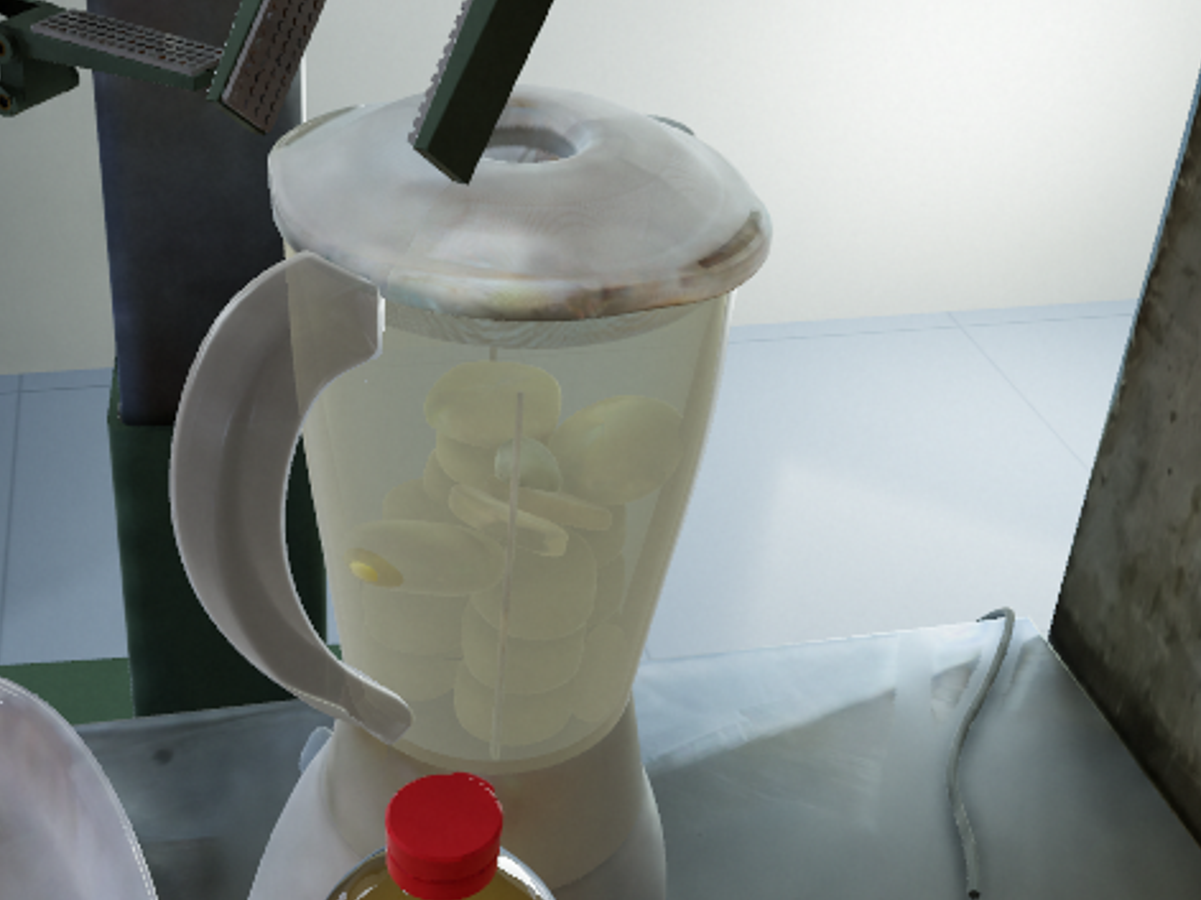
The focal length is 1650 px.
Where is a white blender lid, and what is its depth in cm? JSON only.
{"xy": [575, 177], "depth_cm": 47.3}
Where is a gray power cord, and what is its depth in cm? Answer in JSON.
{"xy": [965, 730], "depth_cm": 88.9}
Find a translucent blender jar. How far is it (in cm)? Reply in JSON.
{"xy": [544, 544], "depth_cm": 49.3}
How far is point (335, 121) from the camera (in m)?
0.535
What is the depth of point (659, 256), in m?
0.463
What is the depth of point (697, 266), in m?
0.462
